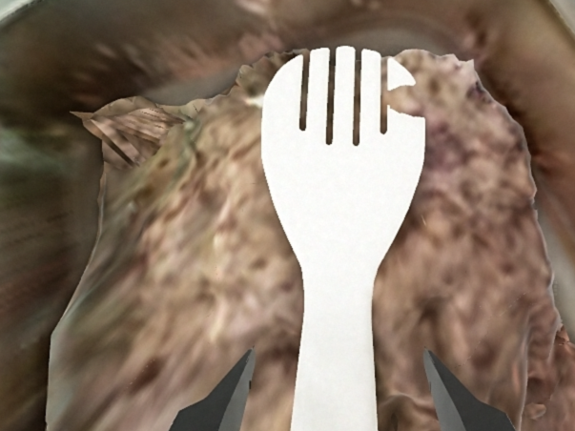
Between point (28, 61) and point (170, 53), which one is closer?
point (28, 61)

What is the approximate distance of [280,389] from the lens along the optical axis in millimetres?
154

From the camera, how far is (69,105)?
185 millimetres

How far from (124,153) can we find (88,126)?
0.029 meters

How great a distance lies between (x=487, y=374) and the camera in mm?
129

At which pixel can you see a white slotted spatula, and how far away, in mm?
[334,396], 134 mm

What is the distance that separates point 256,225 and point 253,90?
10.7 centimetres

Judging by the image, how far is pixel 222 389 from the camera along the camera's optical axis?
10.5 cm

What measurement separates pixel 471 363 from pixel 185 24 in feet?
0.688

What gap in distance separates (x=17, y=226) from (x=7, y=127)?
4.6 cm

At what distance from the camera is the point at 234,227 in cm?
16.2

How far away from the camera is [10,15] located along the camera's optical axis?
5.72 inches

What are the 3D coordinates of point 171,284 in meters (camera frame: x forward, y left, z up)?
(0.167, 0.051, -0.030)

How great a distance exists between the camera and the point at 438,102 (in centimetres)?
15.8

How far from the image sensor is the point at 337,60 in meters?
0.185

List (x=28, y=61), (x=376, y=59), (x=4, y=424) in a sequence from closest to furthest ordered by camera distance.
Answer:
(x=4, y=424) → (x=28, y=61) → (x=376, y=59)

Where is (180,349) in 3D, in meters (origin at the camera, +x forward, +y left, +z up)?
(0.160, 0.044, -0.056)
